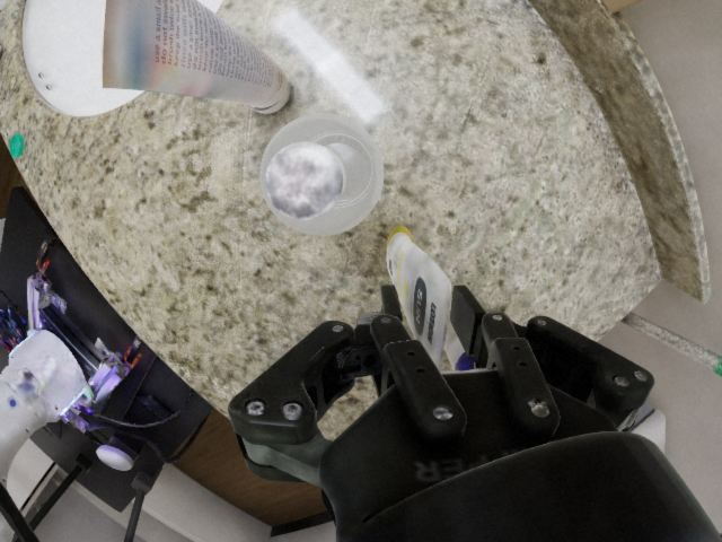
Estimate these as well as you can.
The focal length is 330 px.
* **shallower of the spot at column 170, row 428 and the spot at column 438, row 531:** The spot at column 438, row 531.
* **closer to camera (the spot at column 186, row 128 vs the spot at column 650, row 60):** The spot at column 650, row 60.
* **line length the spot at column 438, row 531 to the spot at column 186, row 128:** 31.8 cm.
